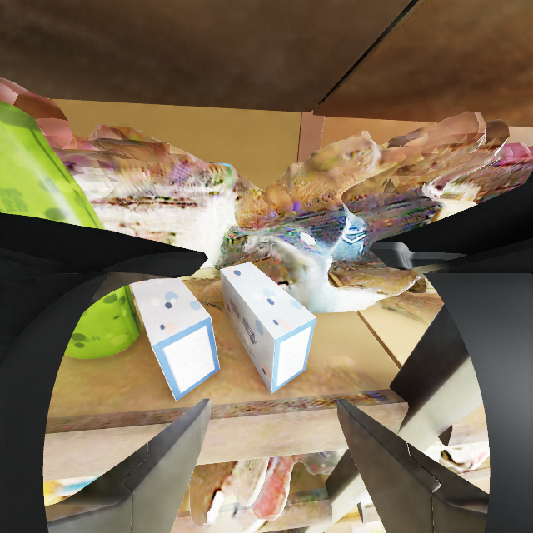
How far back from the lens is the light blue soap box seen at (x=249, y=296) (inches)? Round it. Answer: It's 5 inches away.
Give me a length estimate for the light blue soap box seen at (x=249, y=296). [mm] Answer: That's around 111 millimetres.
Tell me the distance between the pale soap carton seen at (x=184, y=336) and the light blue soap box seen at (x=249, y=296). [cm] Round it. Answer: My estimate is 5 centimetres.
